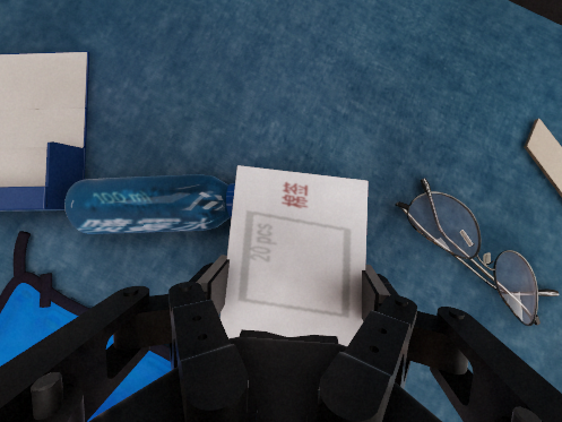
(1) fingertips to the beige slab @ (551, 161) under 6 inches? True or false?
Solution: False.
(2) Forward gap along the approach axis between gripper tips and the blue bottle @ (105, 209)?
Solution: The axial distance from the jaws to the blue bottle @ (105, 209) is 1.0 inches.
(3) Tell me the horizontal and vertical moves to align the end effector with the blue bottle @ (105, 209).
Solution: Along its own axes, the gripper should go toward the blue bottle @ (105, 209) by 5.1 inches to the left and 1.3 inches up.
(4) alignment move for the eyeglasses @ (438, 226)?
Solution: To point right at the eyeglasses @ (438, 226), I need to shift 4.2 inches to the right and 0.7 inches up.
